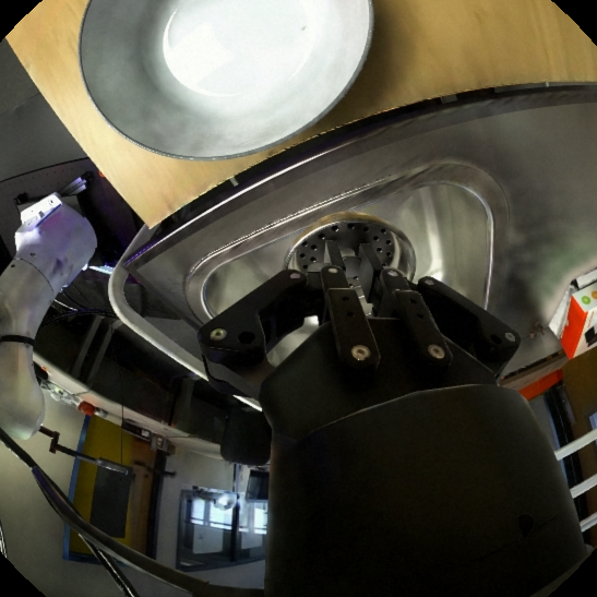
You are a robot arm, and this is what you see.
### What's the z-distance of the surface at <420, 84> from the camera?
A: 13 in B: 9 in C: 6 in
C: 6 in

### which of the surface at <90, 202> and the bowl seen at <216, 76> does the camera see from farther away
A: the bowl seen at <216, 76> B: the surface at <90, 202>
B: the surface at <90, 202>

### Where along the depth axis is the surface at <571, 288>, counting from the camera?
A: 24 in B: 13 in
B: 13 in

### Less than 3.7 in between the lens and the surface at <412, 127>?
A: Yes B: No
B: No

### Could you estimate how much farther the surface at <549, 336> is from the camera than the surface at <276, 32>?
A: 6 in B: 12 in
B: 12 in

